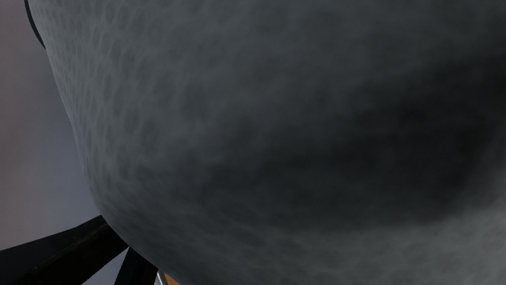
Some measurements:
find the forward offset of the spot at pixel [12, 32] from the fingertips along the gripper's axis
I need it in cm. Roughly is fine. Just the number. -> 10
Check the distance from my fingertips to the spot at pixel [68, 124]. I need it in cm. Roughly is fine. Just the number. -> 25
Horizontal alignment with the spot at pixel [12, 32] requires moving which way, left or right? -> left
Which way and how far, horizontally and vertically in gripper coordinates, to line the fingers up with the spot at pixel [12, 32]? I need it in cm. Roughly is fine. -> left: 24 / up: 6
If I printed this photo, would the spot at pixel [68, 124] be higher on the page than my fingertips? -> yes
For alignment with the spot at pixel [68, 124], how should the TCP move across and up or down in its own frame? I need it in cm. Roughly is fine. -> left: 22 / down: 3
